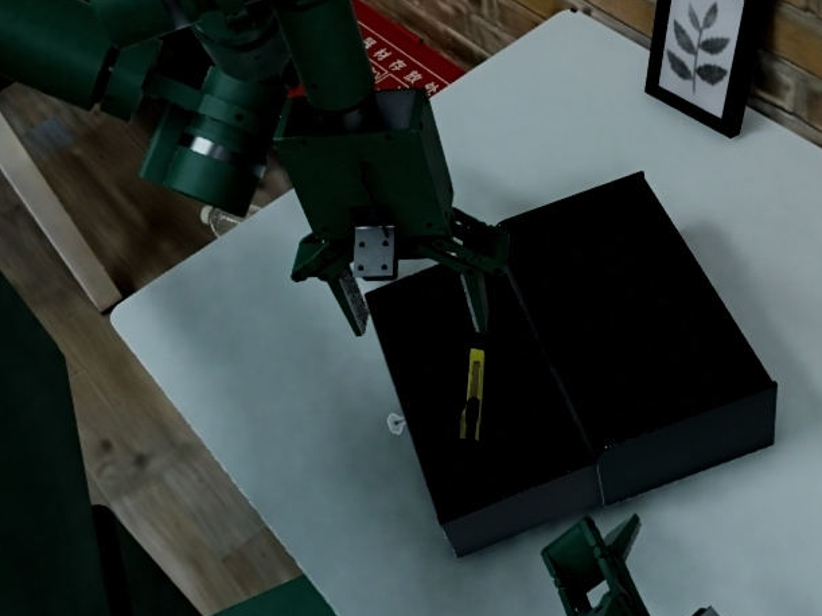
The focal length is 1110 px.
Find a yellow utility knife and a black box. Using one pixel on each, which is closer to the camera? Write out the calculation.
Yellow utility knife: at (478, 386), depth ≈ 93.4 cm
Black box: at (662, 363), depth ≈ 84.3 cm
Compare the depths: 84.3 < 93.4
Closer: black box
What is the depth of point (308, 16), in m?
0.603
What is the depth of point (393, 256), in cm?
72.2
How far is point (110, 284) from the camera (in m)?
2.124
